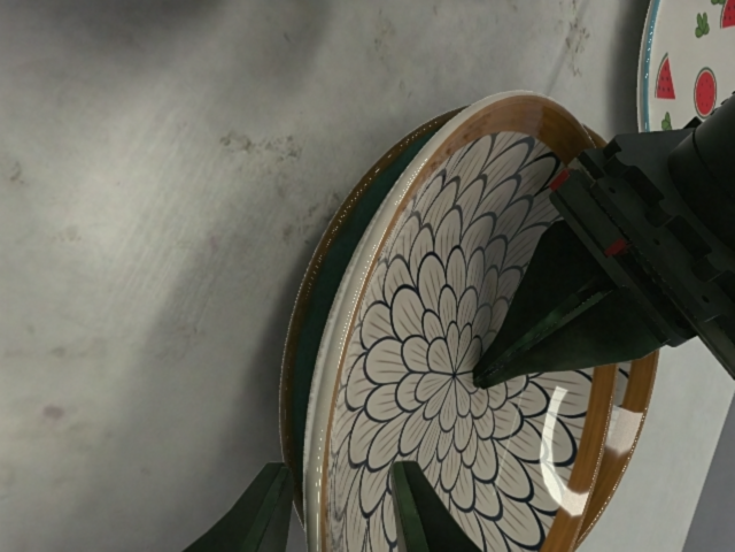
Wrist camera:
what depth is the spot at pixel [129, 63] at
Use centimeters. 15.7 cm, roughly.
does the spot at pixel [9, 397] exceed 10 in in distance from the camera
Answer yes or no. No.
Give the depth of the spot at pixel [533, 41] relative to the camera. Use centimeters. Depth: 25.8 cm.
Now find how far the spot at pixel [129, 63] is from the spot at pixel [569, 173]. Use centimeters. It comes to 13.9 cm.
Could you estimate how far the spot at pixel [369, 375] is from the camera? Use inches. Around 6.7 in.
